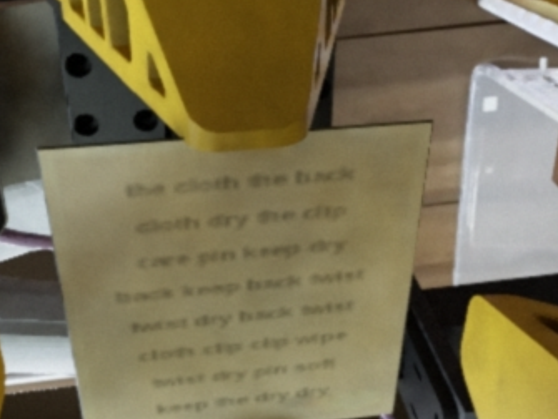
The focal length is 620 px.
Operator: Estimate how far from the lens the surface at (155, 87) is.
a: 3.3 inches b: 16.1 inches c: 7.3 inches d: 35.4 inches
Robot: a
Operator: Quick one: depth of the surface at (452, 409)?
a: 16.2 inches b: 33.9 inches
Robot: a
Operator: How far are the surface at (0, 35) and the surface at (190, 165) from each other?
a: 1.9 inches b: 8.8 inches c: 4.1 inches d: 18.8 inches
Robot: c
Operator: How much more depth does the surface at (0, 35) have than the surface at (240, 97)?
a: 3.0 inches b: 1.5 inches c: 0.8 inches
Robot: a
